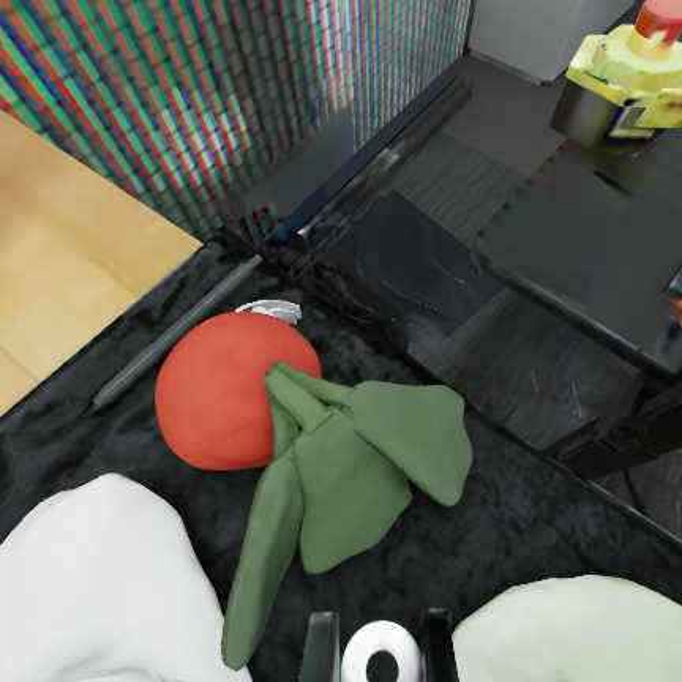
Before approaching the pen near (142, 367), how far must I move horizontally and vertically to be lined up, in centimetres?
left 14 centimetres, then up 4 centimetres
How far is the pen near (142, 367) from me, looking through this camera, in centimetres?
about 24 centimetres
